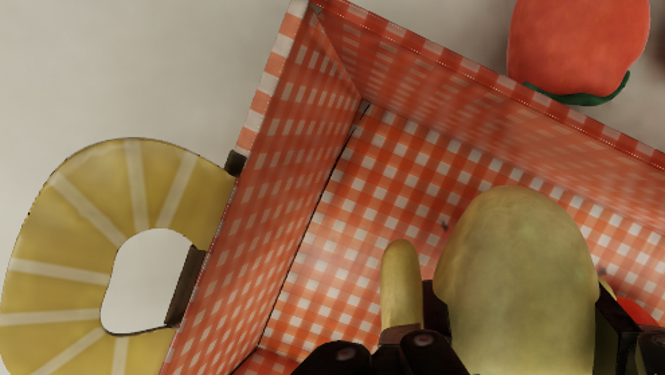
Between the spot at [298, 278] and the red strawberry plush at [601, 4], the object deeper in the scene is the spot at [298, 278].
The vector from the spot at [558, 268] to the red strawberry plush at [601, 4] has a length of 103 millimeters.
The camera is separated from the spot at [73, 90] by 242 millimeters.
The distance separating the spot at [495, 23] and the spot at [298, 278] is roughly 145 millimeters.
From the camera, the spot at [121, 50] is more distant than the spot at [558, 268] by 107 millimeters.
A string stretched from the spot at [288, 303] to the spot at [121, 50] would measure 135 millimeters.
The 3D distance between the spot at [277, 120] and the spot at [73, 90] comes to 140 millimeters.
